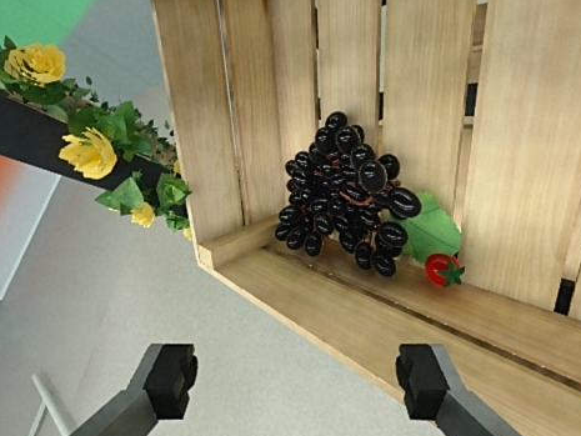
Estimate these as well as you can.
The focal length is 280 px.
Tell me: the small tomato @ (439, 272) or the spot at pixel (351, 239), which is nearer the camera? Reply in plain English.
It's the small tomato @ (439, 272).

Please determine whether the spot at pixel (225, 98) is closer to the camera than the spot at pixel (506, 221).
No

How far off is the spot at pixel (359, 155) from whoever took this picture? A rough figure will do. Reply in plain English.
22 cm or so.

